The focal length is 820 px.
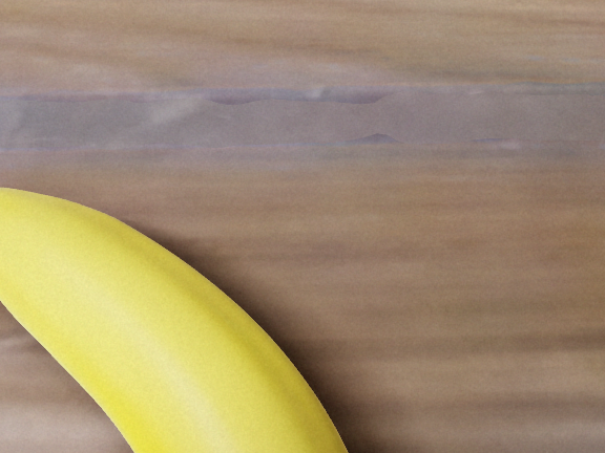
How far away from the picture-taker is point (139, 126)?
232mm

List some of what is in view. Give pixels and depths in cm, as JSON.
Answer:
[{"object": "yellow banana", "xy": [144, 332], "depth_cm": 16.1}]

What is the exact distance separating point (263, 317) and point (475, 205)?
0.215 ft

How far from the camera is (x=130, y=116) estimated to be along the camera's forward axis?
0.768ft

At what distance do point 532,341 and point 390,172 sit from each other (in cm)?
5.9

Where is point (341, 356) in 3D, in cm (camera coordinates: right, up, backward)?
(0.9, -3.1, -19.7)

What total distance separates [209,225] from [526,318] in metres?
0.084

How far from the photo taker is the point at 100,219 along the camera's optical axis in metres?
0.185

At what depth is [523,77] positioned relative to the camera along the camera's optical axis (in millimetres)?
245

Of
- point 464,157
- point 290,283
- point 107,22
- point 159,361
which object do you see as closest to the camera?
point 159,361

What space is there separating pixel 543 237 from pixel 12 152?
5.74 inches

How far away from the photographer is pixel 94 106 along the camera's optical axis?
236 mm

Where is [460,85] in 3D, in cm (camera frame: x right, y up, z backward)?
(4.7, 4.2, -24.3)

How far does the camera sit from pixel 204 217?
21.7cm

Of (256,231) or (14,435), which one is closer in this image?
(14,435)

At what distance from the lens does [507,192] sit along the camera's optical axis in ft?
0.732

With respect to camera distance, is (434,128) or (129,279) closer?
(129,279)

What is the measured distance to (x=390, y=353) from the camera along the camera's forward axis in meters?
0.198
